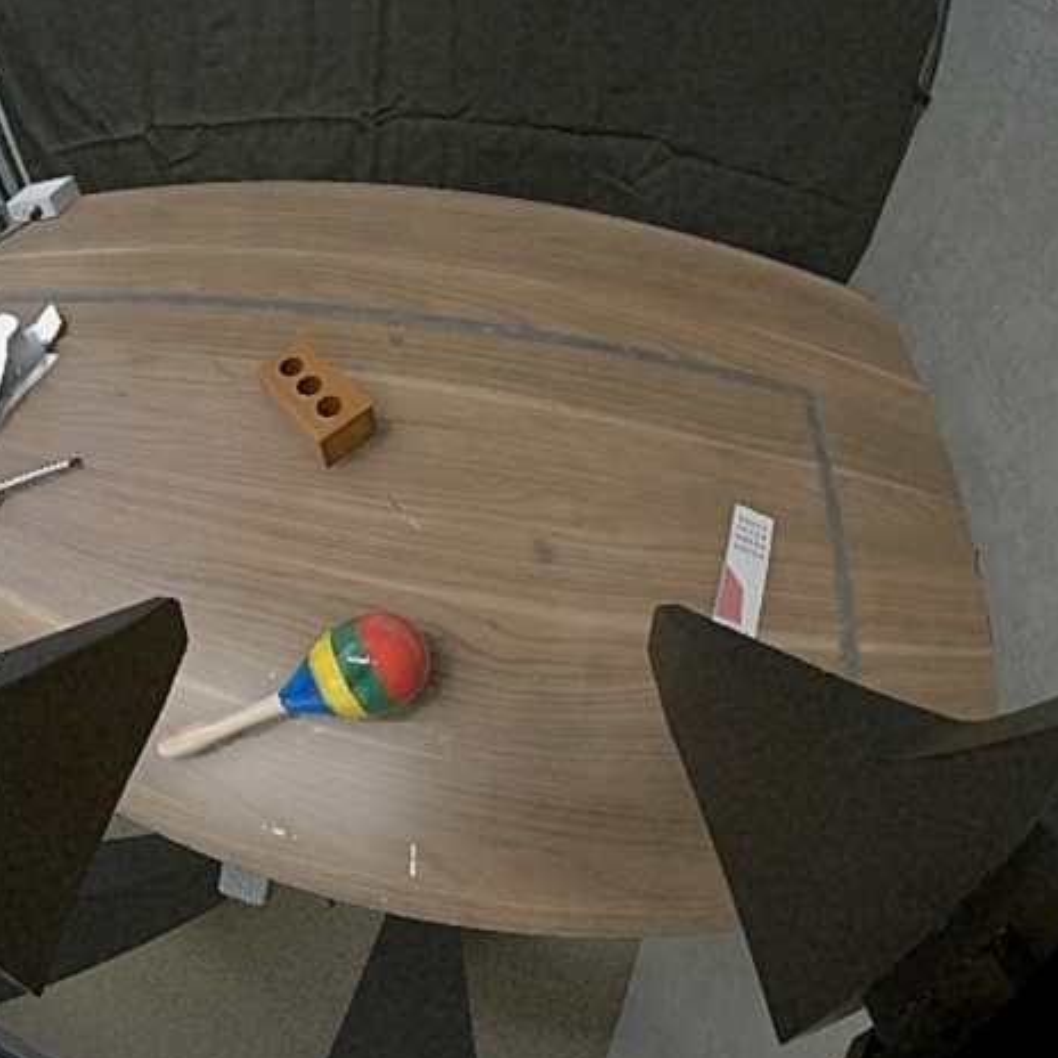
1. For my lab report, what is the width of the brown block at (x=334, y=436)?
5.6 cm.
2. Using depth, how far is the multicoloured maraca at (x=379, y=660) from the white box at (x=26, y=206)?
96.4 cm.
3. Compare the flat white rectangular strip at (x=739, y=568) with the white box at (x=26, y=206): which one is closer to the camera?
The flat white rectangular strip.
4. Okay, the multicoloured maraca at (x=379, y=660) versus the brown block at (x=334, y=436): which one's closer to the camera?
The multicoloured maraca.
